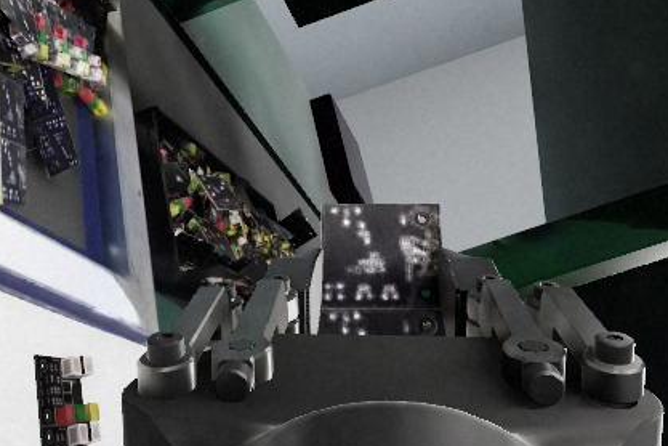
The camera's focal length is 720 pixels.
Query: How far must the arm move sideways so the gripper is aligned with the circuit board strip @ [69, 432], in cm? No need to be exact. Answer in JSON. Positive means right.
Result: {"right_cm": -16}
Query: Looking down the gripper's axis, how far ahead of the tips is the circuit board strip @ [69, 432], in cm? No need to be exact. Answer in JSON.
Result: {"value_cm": 11}
